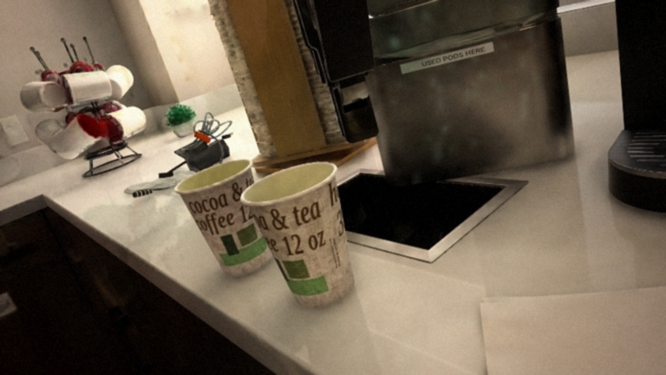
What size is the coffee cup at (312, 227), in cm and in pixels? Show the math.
True size ≈ 13.2 cm
Edge pixels: (281, 170), (348, 292)
Size in the image = √((348 - 281)² + (292 - 170)²) = 139 px
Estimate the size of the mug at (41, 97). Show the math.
True size ≈ 12.9 cm
Edge pixels: (20, 97), (68, 97)
Size in the image = 68 - 20 = 48 px
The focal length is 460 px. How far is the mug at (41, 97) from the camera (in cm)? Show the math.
Distance from the camera = focal length · true size / size in the image = 460 · 12.9 / 48 = 123.6 cm
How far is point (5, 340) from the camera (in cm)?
140.6
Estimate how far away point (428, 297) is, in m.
0.38
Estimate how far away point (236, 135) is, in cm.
139.7
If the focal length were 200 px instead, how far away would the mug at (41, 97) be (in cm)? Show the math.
Distance from the camera = focal length · true size / size in the image = 200 · 12.9 / 48 = 53.8 cm
